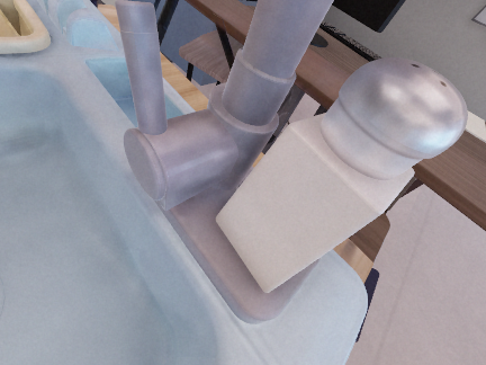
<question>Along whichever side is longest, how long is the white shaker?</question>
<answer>7.5 cm.</answer>
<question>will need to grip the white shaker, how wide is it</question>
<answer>2.9 cm.</answer>
